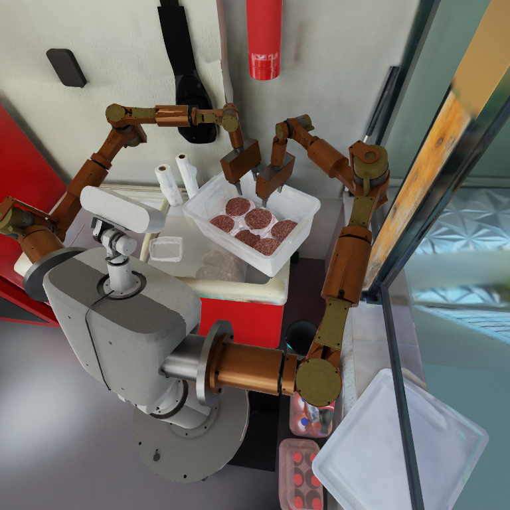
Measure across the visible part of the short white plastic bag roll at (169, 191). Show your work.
Actual size ≈ 21.9 cm
Opposite edges: (159, 164), (176, 207)
Size in the image = √((176 - 159)² + (207 - 164)²) = 46 px
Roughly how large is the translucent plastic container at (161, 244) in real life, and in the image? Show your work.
Actual size ≈ 15.2 cm
Opposite edges: (148, 249), (183, 249)
Size in the image = 183 - 148 = 35 px
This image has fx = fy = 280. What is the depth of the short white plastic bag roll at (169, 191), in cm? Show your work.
Depth = focal length × actual size / size in the image = 280 × 21.9 / 46 = 133.3 cm
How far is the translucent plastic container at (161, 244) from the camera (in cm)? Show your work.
Depth = focal length × actual size / size in the image = 280 × 15.2 / 35 = 121.6 cm
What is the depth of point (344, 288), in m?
0.48
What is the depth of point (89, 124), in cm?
128.2
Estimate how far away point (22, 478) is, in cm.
146.8
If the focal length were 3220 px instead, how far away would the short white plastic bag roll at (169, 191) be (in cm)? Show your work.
Depth = focal length × actual size / size in the image = 3220 × 21.9 / 46 = 1533.0 cm
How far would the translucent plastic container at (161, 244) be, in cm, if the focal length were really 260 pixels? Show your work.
Depth = focal length × actual size / size in the image = 260 × 15.2 / 35 = 112.9 cm
